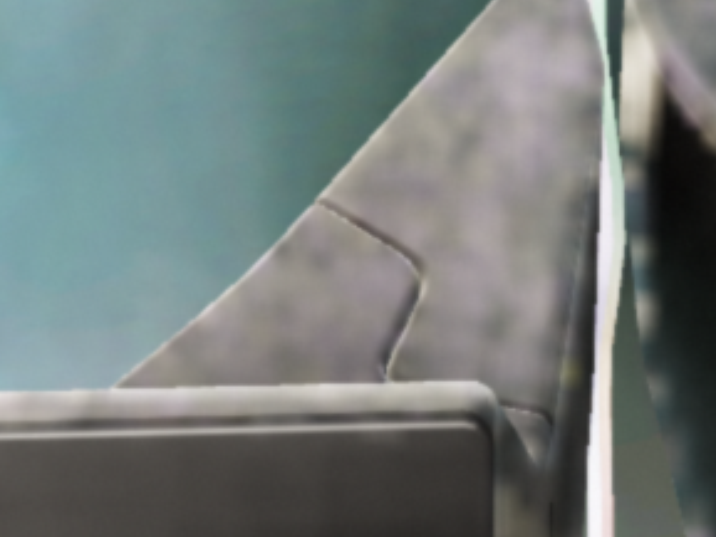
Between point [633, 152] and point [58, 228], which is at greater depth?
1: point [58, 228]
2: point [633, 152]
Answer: 1
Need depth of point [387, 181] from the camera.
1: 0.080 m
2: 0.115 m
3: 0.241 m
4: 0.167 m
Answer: 1
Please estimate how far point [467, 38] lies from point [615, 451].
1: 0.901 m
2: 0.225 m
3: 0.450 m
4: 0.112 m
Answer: 4
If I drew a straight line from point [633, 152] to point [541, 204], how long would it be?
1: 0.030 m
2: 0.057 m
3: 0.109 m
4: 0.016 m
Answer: 1
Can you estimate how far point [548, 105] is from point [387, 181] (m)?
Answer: 0.011 m
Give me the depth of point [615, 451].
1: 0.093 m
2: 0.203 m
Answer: 2
